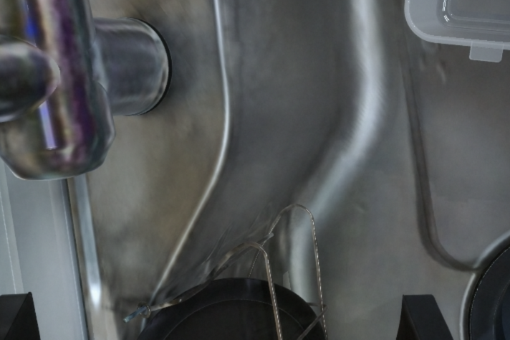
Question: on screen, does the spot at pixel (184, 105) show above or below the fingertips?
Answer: In the image, the spot at pixel (184, 105) is above the fingertips.

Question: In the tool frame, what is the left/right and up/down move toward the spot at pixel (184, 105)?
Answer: The in-plane displacement from the gripper axis to the spot at pixel (184, 105) amounts to 1.1 inches left and 0.7 inches down.

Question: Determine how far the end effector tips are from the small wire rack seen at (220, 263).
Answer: Right now, the small wire rack seen at (220, 263) is 8.6 inches from the gripper tips.

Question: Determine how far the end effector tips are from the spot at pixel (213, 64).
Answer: Right now, the spot at pixel (213, 64) is 6.9 inches from the gripper tips.

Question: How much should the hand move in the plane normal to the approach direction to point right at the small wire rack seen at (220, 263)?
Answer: The sideways and vertical offset from the gripper's axis to the small wire rack seen at (220, 263) is 0.4 inches left and 4.8 inches down.

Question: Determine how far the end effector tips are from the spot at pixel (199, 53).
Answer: Right now, the spot at pixel (199, 53) is 7.1 inches from the gripper tips.

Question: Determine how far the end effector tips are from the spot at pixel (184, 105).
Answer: Right now, the spot at pixel (184, 105) is 7.0 inches from the gripper tips.

